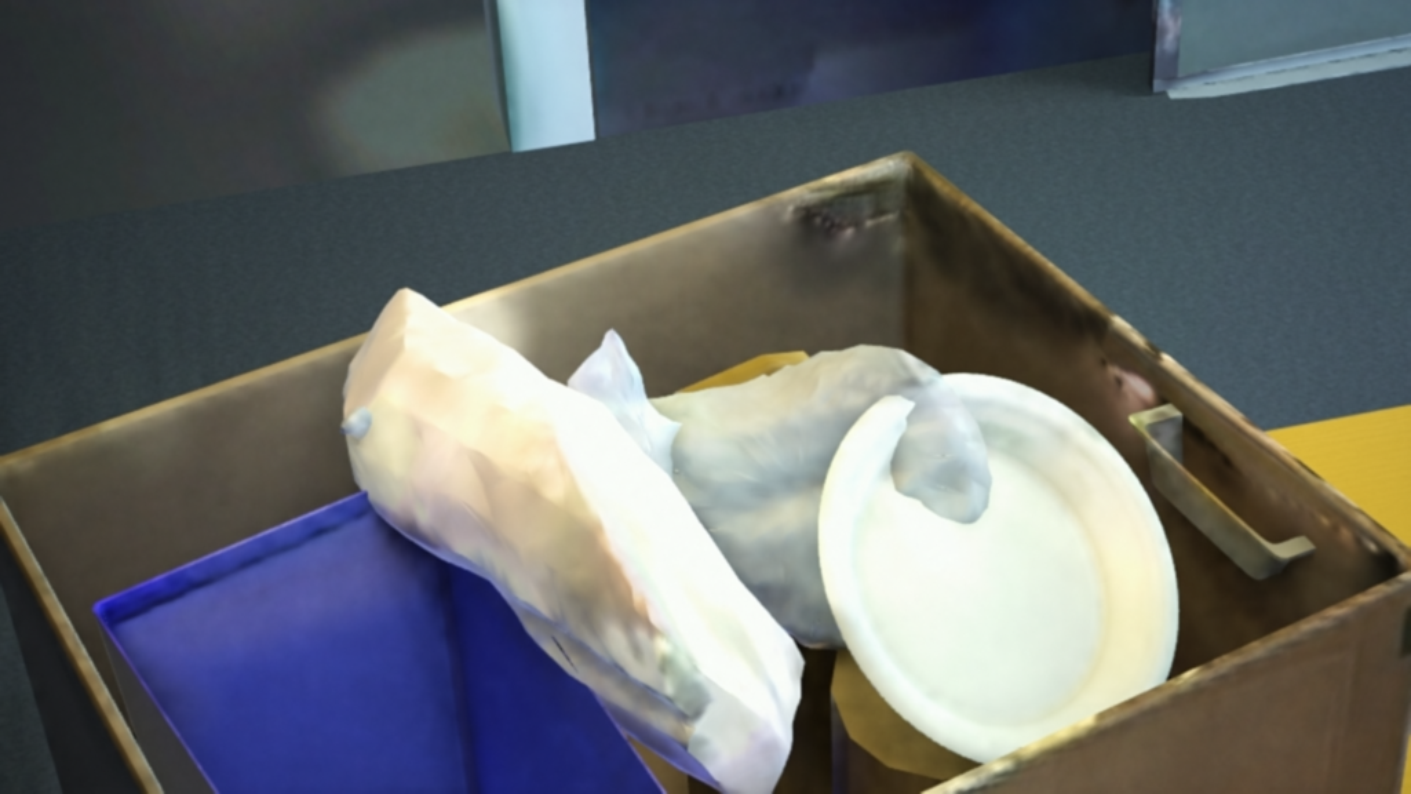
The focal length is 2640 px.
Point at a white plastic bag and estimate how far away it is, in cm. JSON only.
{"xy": [652, 615], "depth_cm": 93.7}
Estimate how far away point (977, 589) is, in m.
1.069
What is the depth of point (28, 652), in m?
1.127
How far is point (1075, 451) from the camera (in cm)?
110.5
